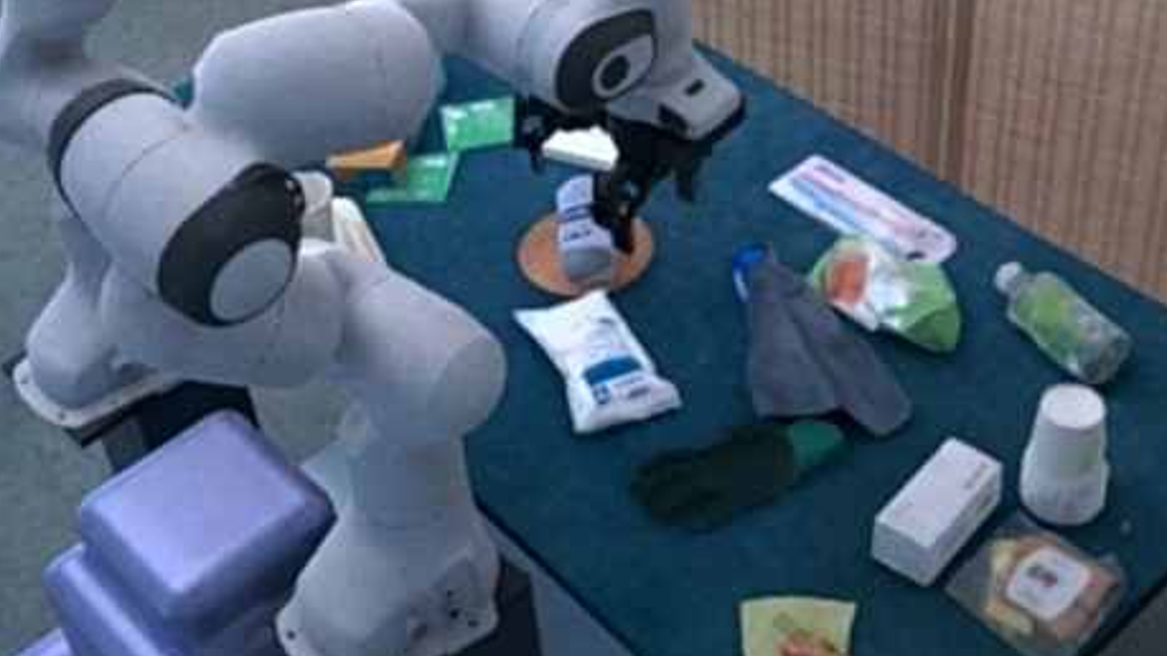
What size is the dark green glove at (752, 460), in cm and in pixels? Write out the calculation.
Real size ≈ 21.5 cm
Endpoints: (643, 506), (836, 426)
Size in the image = √((836 − 643)² + (506 − 426)²) = 209 px
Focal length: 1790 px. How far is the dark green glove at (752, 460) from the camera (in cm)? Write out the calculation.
Depth = focal length × real size ÷ size in the image = 1790 × 21.5 ÷ 209 = 184.1 cm
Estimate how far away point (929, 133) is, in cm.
288.4
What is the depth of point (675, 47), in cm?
155.8
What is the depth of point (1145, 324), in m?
1.942
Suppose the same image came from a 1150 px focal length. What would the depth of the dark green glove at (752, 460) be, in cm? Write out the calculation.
Depth = focal length × real size ÷ size in the image = 1150 × 21.5 ÷ 209 = 118.3 cm
